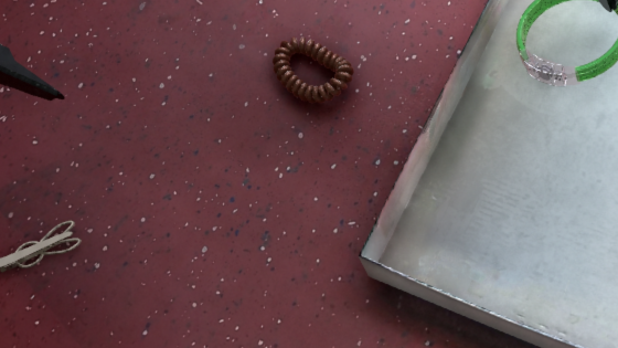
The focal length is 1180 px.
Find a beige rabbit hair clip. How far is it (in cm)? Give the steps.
Location: (12, 259)
Edges: (1, 272), (72, 233)
Size in the image = sqrt((72 - 1)^2 + (272 - 233)^2) = 81 px
Actual size: about 5.3 cm
Distance from the camera = focal length * actual size / size in the image = 1180 * 5.3 / 81 = 77.2 cm
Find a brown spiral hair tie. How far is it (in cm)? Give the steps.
Location: (343, 69)
Edges: (295, 96), (323, 47)
Size in the image = sqrt((323 - 295)^2 + (96 - 47)^2) = 56 px
Actual size: about 4.0 cm
Distance from the camera = focal length * actual size / size in the image = 1180 * 4.0 / 56 = 84.3 cm
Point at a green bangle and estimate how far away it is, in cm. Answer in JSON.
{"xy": [544, 73], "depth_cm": 76.4}
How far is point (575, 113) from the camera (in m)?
0.781
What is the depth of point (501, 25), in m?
0.818
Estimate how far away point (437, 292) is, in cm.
70.5
